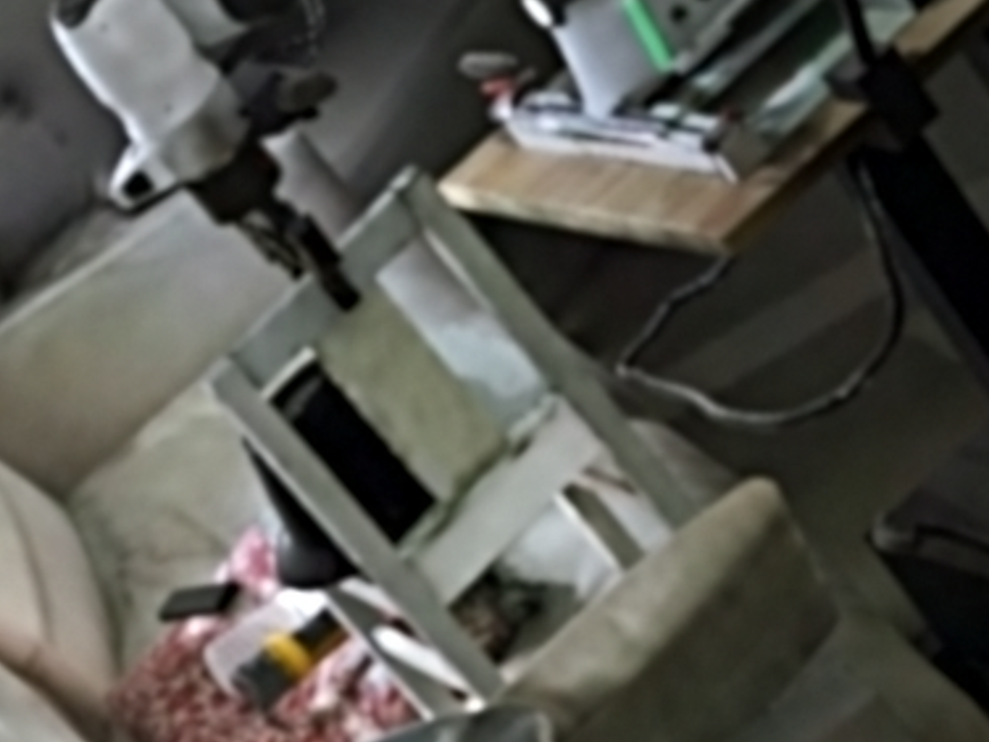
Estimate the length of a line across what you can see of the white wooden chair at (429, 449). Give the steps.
Physical size ~ 26.5 cm
Endpoints: (329, 531), (562, 341)
Size in the image = sqrt((562 - 329)**2 + (531 - 341)**2) = 301 px
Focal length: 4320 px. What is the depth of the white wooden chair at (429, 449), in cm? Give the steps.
Depth = focal length * physical size / size in the image = 4320 * 26.5 / 301 = 380.3 cm
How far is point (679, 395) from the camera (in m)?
4.292
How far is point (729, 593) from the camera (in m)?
3.516
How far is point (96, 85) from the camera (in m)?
3.518
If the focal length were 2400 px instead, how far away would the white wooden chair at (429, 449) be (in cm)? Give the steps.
Depth = focal length * physical size / size in the image = 2400 * 26.5 / 301 = 211.3 cm
